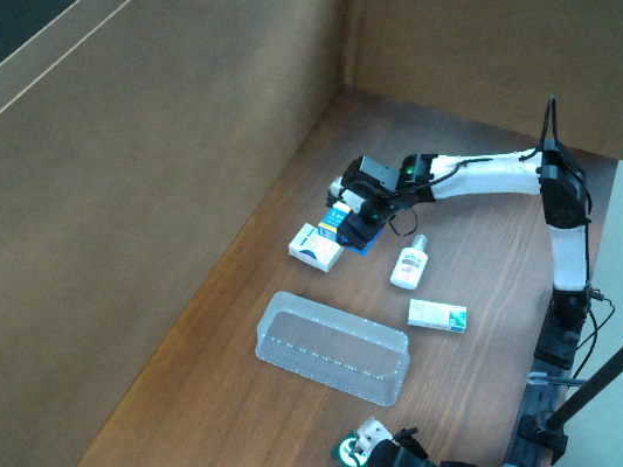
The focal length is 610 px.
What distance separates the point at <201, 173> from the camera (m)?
1.22 m
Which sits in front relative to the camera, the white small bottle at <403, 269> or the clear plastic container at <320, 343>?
The clear plastic container
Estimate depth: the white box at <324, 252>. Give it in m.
1.42 m
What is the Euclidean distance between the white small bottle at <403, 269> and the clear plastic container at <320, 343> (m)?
0.30 m
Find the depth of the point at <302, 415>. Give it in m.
1.23 m
